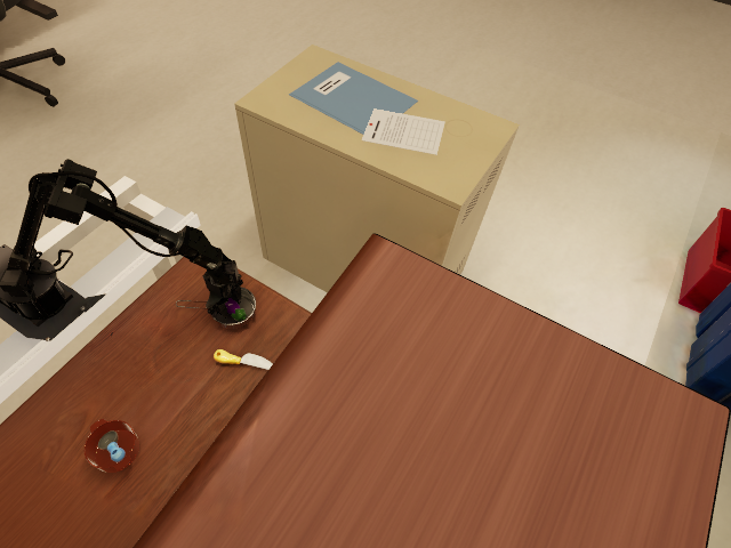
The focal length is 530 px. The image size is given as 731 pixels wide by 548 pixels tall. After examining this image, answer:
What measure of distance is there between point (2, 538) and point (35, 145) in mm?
2103

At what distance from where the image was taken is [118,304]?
6.363ft

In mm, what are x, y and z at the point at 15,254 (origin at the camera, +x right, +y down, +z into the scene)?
(-631, -36, 936)

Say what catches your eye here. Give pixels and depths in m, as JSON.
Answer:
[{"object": "knife", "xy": [249, 360], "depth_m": 1.062}, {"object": "bowl", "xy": [96, 459], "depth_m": 0.937}, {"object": "silver pot", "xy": [227, 322], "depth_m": 1.119}]

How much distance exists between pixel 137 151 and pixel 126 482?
189.9 centimetres

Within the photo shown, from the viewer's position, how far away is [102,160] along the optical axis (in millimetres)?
2392

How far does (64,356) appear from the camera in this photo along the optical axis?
71.02 inches

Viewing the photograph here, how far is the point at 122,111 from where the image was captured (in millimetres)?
2607

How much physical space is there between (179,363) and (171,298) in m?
0.164

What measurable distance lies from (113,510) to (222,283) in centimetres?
43.2

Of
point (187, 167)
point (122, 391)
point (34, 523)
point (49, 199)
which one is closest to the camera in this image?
point (49, 199)

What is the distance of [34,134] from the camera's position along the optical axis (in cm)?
247.8

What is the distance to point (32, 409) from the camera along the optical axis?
0.988 metres

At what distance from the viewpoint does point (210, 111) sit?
2.638 m

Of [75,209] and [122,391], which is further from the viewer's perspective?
[122,391]

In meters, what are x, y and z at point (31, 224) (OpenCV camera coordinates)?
(-0.569, -0.084, 0.884)

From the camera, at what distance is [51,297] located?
3.363 feet

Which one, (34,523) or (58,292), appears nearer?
(34,523)
